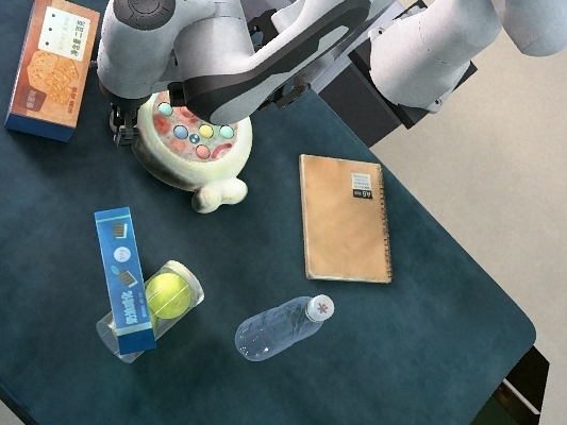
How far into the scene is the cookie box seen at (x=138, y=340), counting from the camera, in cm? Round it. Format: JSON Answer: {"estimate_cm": 119}
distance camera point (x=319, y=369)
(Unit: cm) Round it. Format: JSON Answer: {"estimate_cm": 141}
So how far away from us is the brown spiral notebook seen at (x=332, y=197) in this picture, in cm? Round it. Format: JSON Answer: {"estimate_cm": 151}
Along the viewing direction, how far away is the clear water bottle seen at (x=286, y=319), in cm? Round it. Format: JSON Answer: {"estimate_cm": 121}
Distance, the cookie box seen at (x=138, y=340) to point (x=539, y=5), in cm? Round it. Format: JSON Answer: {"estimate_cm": 71}
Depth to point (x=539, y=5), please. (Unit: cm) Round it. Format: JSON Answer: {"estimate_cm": 128}
